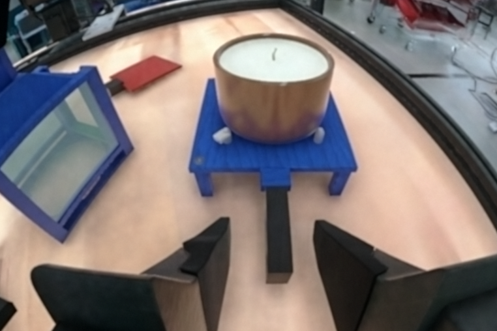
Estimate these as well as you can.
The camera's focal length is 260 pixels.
camera depth of the point at (x=34, y=72) (cm): 13.0
the candle forward offset from the gripper tips along the tool axis (cm): 2.5
fingertips to the lantern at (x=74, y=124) (cm): 12.2
the candle alignment move from the gripper axis (cm): 0.5 left / 6.8 up
the point at (x=34, y=72) side-to-side offset relative to the gripper (cm): 17.0 left
